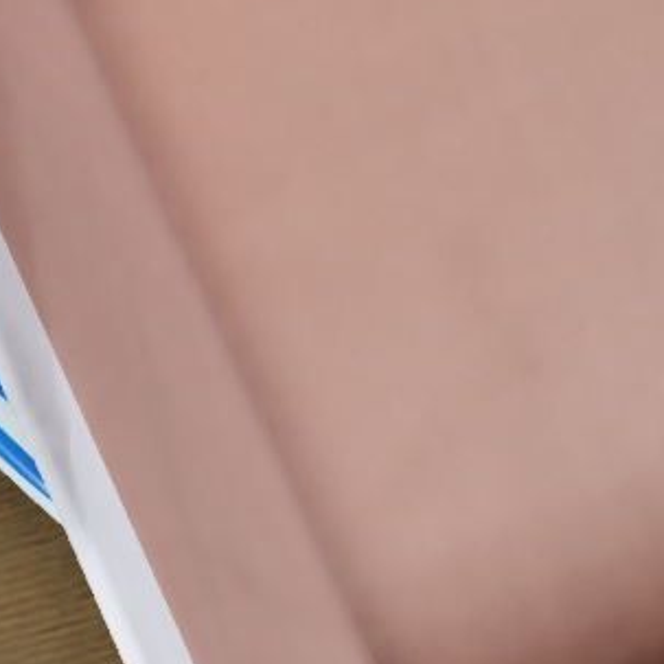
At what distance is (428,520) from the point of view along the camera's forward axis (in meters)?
0.228

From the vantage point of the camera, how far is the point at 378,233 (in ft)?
0.747

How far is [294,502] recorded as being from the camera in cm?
22.6

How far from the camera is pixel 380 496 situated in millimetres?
229

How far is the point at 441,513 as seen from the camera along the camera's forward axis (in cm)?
22.8

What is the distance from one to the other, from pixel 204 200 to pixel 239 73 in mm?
19

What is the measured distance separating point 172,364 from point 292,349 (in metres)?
0.038

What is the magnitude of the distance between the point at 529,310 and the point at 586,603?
0.133 feet

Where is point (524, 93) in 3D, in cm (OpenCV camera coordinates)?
(2.7, -3.3, 22.4)

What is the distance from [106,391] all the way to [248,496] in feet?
0.138

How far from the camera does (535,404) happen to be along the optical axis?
0.741 ft

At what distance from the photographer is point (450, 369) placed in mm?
227

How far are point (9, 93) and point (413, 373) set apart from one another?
0.075 meters

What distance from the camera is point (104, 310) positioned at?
6.97 inches

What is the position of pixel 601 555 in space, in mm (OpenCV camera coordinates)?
(37, 30, 225)

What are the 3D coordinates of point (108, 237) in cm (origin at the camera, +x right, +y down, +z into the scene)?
(-2.6, -1.1, 19.2)

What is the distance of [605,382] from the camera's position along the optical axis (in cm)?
22.4

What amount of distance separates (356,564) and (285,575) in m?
0.029
